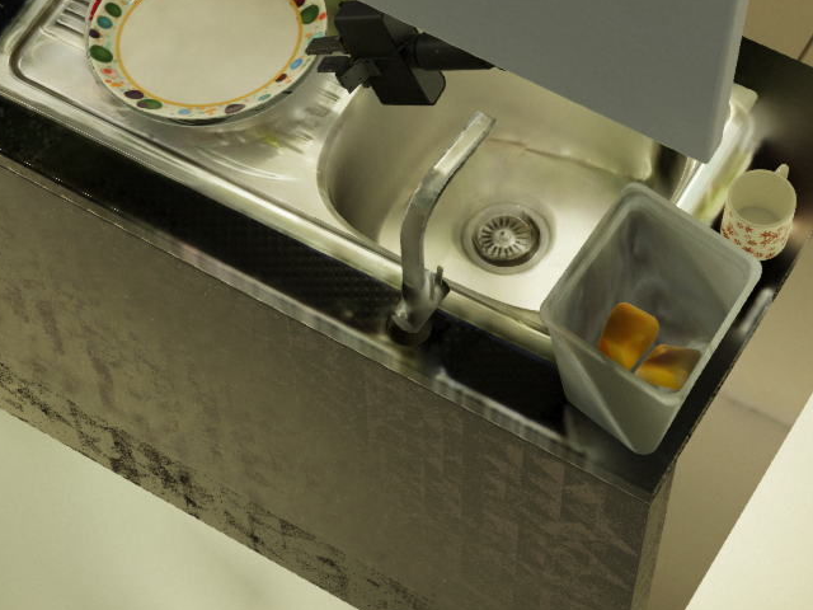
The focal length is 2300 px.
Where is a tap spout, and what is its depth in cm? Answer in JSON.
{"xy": [464, 145], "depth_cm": 254.1}
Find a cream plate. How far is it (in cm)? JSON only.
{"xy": [183, 27], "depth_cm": 290.6}
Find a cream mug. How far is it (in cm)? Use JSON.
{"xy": [760, 221], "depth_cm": 274.8}
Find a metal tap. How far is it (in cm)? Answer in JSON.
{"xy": [414, 324], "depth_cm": 265.7}
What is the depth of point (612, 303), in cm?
267.8
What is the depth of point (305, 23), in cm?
288.5
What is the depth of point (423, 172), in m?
3.029
